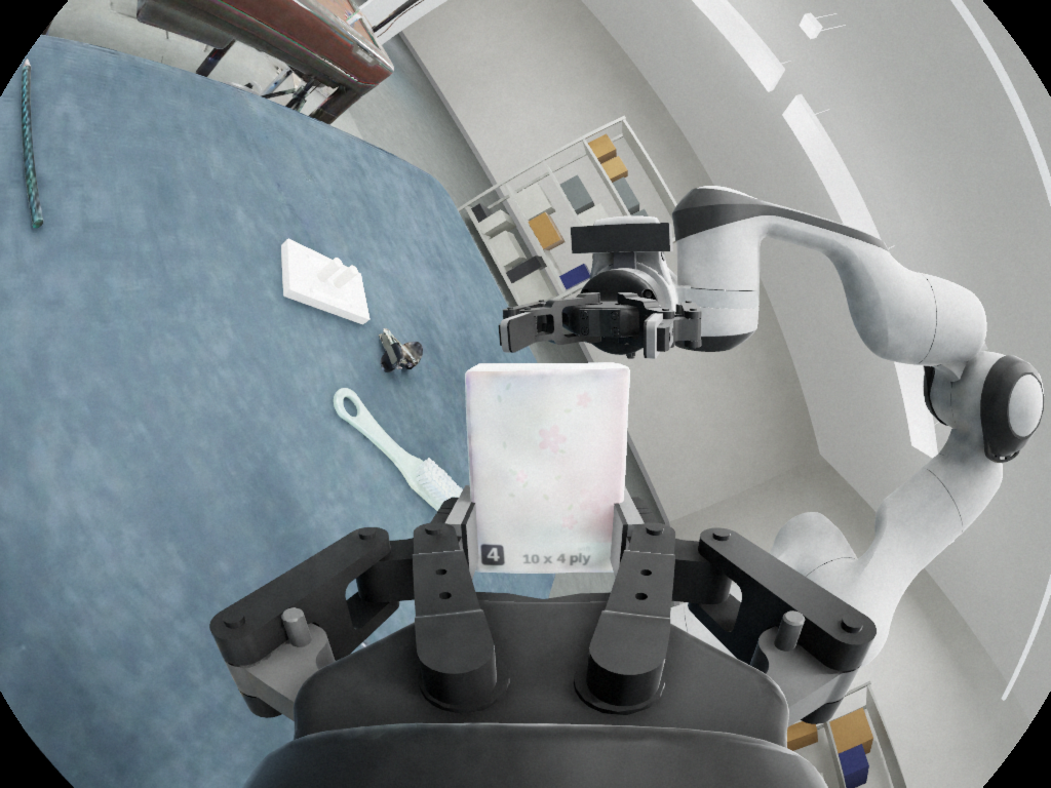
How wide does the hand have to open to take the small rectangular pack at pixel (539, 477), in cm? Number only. 5.1
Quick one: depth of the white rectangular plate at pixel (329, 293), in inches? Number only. 13.4
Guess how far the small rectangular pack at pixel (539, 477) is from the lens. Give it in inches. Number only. 5.2
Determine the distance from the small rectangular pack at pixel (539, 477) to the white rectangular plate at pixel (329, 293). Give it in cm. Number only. 29.9
